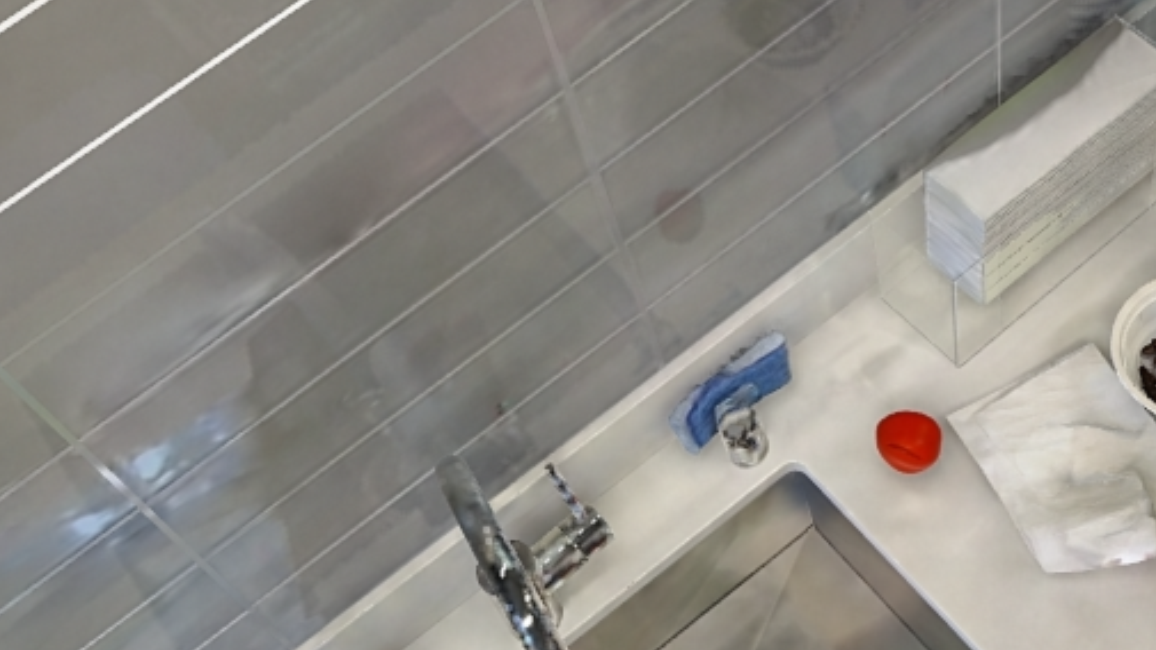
**I'm curious how wide the crumpled white paper towel near (1104, 481) is. [m]**
From the image, the width of the crumpled white paper towel near (1104, 481) is estimated at 0.16 m.

**The clear holder — depth in m?**
The clear holder lies at roughly 1.57 m from the camera.

**Give an estimate of the distance between the white bowl near (1150, 321) and the crumpled white paper towel near (1104, 481). [m]**
The actual distance between the white bowl near (1150, 321) and the crumpled white paper towel near (1104, 481) is close to 0.17 m.

